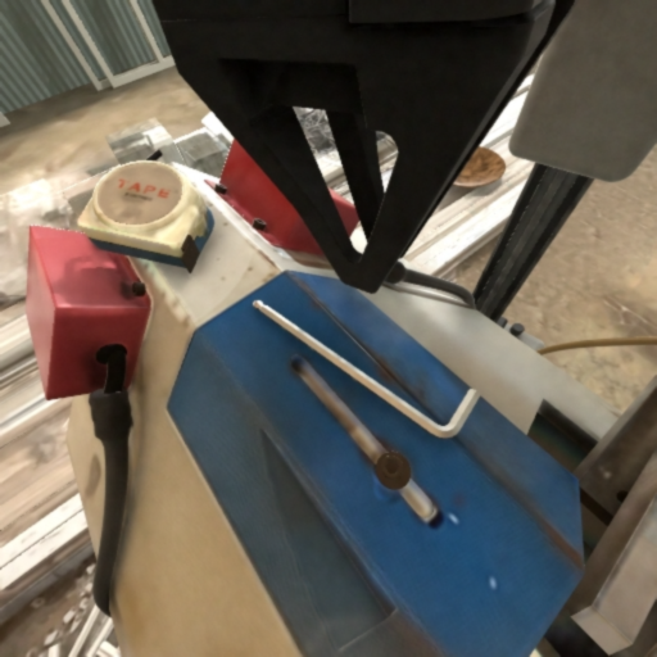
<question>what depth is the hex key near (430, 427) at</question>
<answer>12.7cm</answer>
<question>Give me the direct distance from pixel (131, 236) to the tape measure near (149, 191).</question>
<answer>3.1cm</answer>
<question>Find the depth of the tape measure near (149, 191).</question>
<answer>18.3cm</answer>
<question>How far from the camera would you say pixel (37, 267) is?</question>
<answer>19.8cm</answer>
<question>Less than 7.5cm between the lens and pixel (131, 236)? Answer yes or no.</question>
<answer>no</answer>
